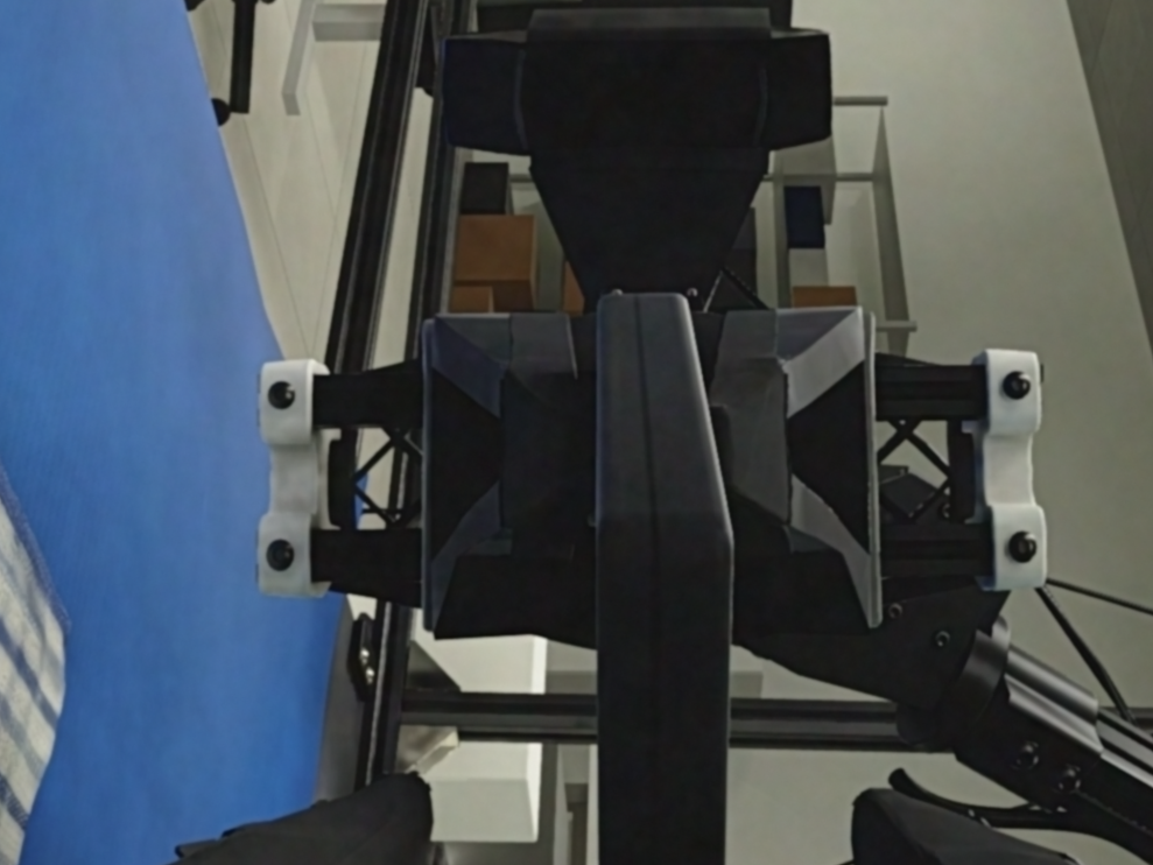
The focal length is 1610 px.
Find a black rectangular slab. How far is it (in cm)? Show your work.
Pixel: (647, 563)
Edges: (596, 673), (729, 673)
Size in pixels = 729 - 596 = 133 px
Physical size ≈ 1.4 cm
Distance from the camera = focal length * physical size / size in pixels = 1610 * 1.4 / 133 = 16.9 cm
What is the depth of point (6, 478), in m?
0.369
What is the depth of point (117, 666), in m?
0.452
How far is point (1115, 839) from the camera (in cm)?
47.1
